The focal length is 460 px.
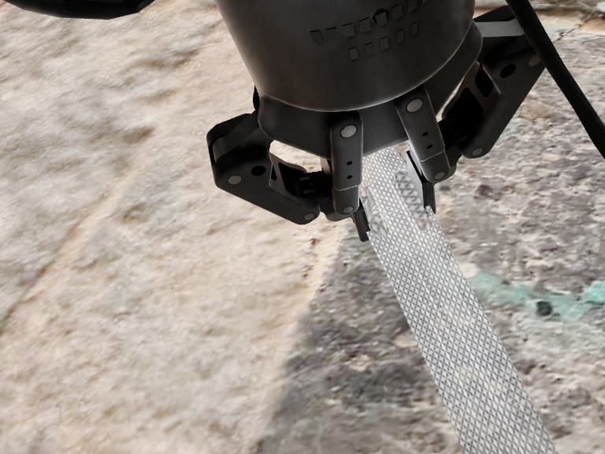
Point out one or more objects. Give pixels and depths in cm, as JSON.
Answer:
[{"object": "narrow gray mesh strip", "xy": [432, 279], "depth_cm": 21.9}]

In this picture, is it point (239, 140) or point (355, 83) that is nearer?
point (355, 83)

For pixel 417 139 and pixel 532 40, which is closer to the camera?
pixel 532 40

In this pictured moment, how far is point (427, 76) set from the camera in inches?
5.04

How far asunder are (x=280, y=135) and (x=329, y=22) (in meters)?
0.065

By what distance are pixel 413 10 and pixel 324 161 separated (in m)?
0.101

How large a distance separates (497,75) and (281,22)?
0.097 metres

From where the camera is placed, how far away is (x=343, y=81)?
12.2 centimetres

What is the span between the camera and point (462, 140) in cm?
20.5

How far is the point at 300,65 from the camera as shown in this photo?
12.0 centimetres

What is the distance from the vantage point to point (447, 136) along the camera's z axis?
0.208 m

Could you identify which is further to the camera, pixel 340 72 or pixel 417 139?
pixel 417 139

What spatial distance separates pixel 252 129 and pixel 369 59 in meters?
0.067

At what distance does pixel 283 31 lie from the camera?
11.1 cm

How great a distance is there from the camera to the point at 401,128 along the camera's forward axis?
0.181m

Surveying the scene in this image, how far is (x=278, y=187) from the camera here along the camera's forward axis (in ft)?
0.641

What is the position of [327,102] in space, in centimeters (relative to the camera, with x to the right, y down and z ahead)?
(0.7, -3.6, 13.0)

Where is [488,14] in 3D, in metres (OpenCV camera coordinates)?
(0.071, -0.081, 0.175)
